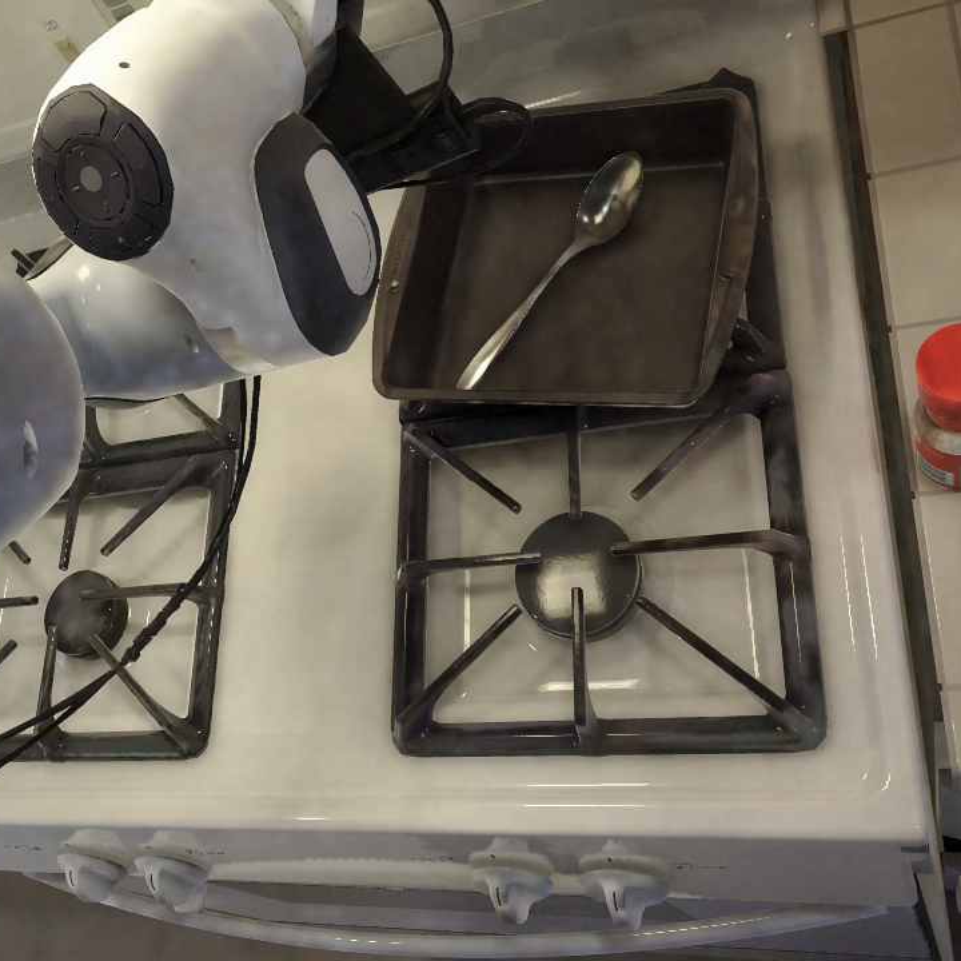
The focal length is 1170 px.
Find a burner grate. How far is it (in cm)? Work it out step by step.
Pixel: (789, 554)
Edges: (395, 575), (812, 560)
Apparent span = √((812 − 395)² + (575 − 560)²) = 417 px
True span ≈ 25.3 cm
Depth = focal length × true span / apparent span = 1170 × 25.3 / 417 = 71.0 cm
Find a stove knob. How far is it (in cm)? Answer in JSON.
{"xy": [99, 881], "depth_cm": 88.8}
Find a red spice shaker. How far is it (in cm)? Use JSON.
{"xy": [957, 466], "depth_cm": 62.3}
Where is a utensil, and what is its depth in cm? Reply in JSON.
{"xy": [614, 210], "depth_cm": 77.9}
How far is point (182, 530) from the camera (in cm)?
92.7
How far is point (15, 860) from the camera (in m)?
0.940
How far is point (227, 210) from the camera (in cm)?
49.8
